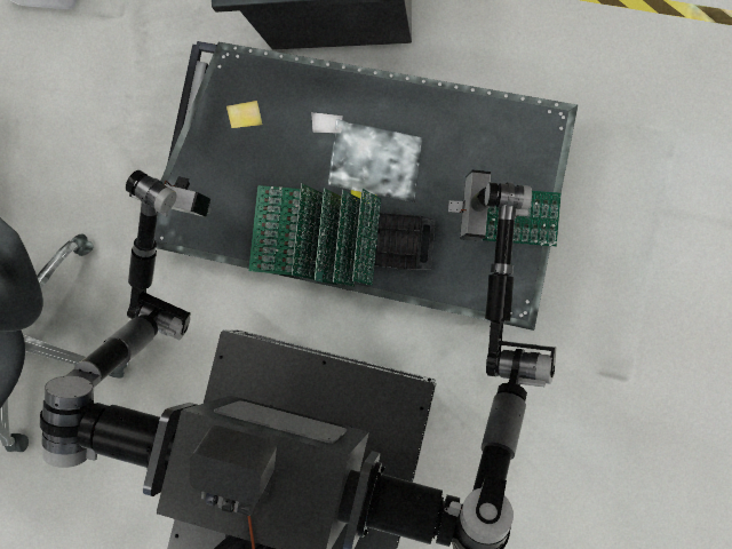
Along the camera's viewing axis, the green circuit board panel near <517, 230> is 6.2 ft out.
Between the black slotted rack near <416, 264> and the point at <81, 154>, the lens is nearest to the black slotted rack near <416, 264>.
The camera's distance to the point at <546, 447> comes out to 6.6 ft.
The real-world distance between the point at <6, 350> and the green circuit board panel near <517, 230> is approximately 4.0 ft.
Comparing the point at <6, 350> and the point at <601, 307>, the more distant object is the point at <601, 307>.
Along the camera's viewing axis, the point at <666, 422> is 6.5 ft out.
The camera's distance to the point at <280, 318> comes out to 7.0 ft.
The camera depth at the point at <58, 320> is 7.2 ft.
